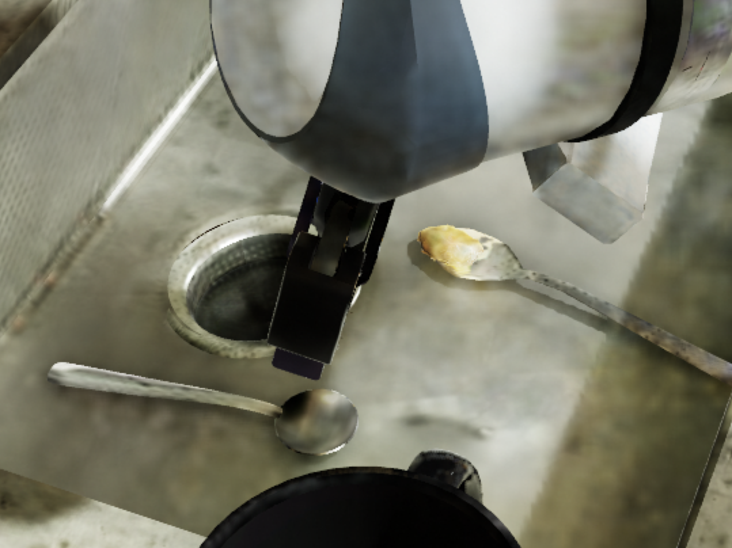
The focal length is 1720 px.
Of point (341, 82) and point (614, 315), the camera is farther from point (614, 315).
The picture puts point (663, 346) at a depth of eighty-seven centimetres.
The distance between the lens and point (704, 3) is forty-seven centimetres.
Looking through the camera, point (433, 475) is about forty-five centimetres away.
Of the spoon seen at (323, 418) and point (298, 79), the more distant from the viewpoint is the spoon seen at (323, 418).
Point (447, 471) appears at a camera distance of forty-five centimetres.
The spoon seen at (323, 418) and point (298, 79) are forty-three centimetres apart.
